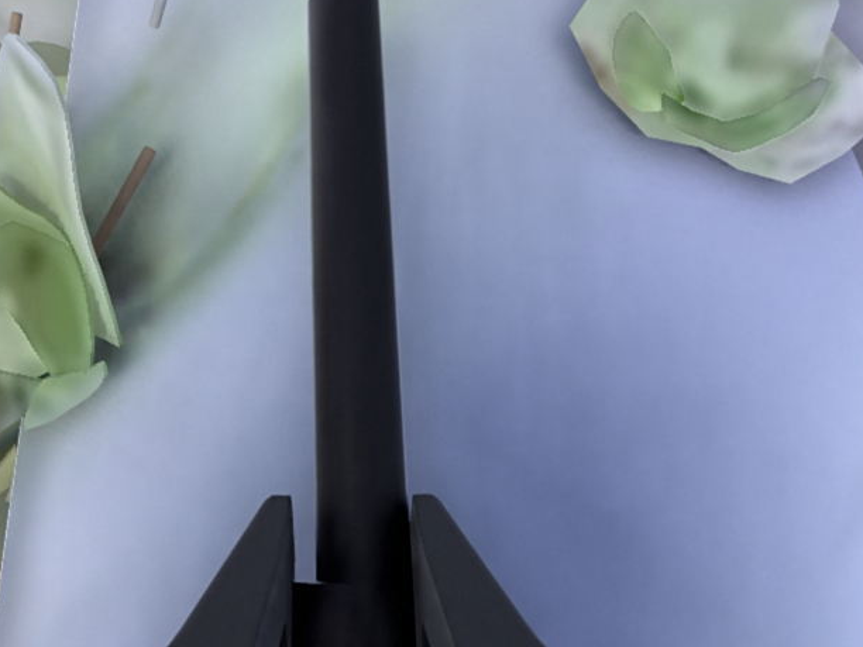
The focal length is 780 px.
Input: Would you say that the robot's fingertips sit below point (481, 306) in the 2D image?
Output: Yes.
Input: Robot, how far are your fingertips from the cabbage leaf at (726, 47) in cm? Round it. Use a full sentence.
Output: Measured from the fingertips, the cabbage leaf at (726, 47) is 13 cm away.
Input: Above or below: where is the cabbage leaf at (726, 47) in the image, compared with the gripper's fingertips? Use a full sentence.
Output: In the image, the cabbage leaf at (726, 47) is above the gripper's fingertips.
